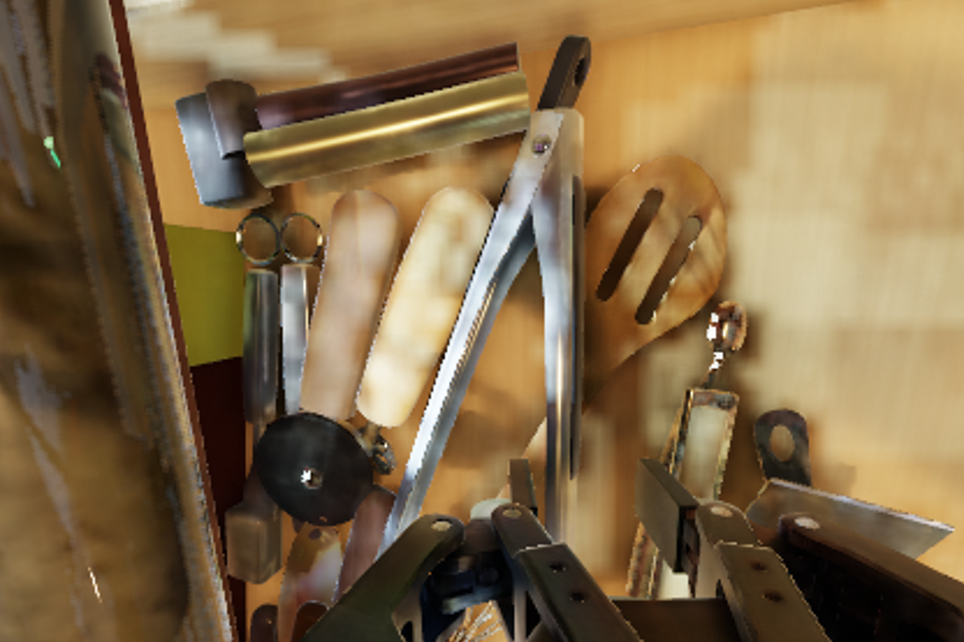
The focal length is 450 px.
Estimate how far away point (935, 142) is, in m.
0.152
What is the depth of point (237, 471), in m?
0.246
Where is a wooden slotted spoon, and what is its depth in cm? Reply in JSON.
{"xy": [601, 334], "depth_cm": 18.2}
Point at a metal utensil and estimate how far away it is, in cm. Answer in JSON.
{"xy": [295, 314], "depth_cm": 21.1}
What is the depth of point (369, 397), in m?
0.208
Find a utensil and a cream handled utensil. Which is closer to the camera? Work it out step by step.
Utensil: pixel (466, 91), depth ≈ 15.7 cm
Cream handled utensil: pixel (422, 272), depth ≈ 18.8 cm
Comparison: 15.7 < 18.8
Answer: utensil
